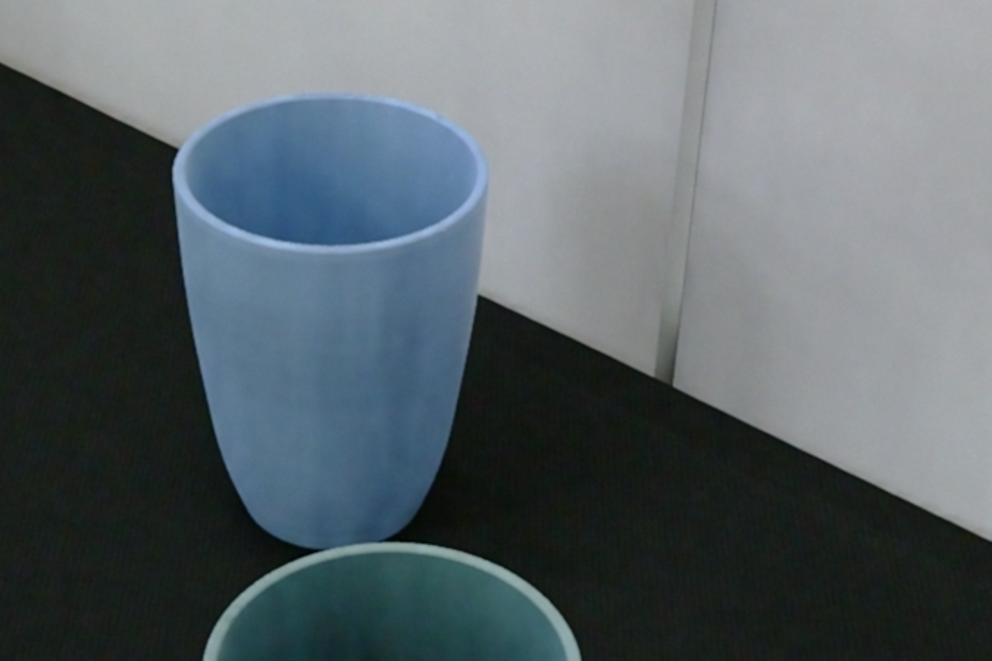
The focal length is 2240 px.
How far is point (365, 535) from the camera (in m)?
0.599
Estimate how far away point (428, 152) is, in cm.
58.7
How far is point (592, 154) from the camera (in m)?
0.651
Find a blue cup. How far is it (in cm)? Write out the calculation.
Position in the image: (357, 294)
Endpoints: (191, 320), (473, 320)
Size in pixels = 473 - 191 = 282 px
Physical size: about 7.1 cm
Distance from the camera = focal length * physical size / size in pixels = 2240 * 7.1 / 282 = 56.4 cm
